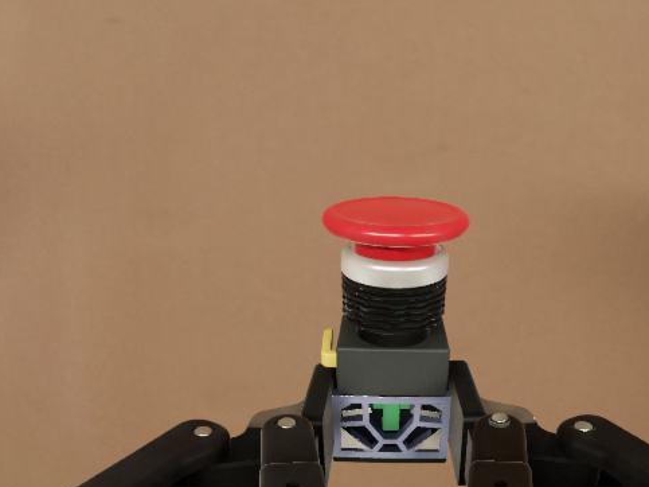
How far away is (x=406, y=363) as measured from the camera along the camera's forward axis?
0.461 ft

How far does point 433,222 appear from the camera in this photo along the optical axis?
12.8 centimetres

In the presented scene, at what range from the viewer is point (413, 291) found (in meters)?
0.132

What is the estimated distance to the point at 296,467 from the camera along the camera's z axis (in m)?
0.092

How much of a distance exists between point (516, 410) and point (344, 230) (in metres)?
0.063

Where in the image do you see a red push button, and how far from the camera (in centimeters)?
(380,307), 13.5 centimeters

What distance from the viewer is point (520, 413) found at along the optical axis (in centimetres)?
12.2

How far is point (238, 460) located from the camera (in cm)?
11.0

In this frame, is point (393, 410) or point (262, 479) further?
point (393, 410)

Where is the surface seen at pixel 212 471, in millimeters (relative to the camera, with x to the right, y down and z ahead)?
(-25, 49, 107)

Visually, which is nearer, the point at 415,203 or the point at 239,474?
the point at 239,474

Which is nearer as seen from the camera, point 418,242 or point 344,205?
point 418,242

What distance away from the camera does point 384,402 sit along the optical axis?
0.145m

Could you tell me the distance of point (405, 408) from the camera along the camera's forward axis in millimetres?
146

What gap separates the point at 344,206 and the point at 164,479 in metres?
0.085

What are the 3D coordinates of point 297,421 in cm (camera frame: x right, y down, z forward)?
(-0.7, 4.1, 11.7)
